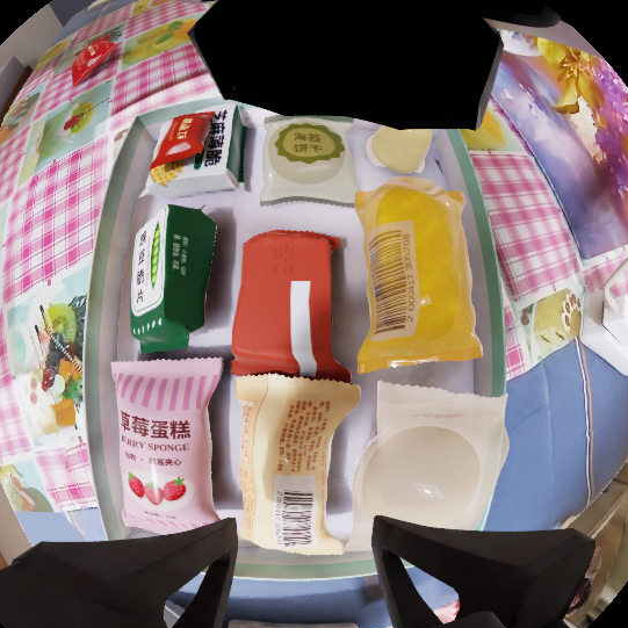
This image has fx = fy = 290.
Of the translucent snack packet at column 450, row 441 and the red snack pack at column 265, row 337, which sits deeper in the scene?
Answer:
The red snack pack
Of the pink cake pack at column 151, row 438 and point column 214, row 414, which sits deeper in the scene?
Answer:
Point column 214, row 414
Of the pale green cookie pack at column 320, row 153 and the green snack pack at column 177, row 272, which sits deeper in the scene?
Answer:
The pale green cookie pack
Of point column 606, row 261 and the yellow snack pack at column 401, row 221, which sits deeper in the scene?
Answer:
Point column 606, row 261
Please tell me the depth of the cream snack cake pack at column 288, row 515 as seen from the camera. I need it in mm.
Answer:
102 millimetres
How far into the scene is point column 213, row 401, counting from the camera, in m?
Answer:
0.147 metres
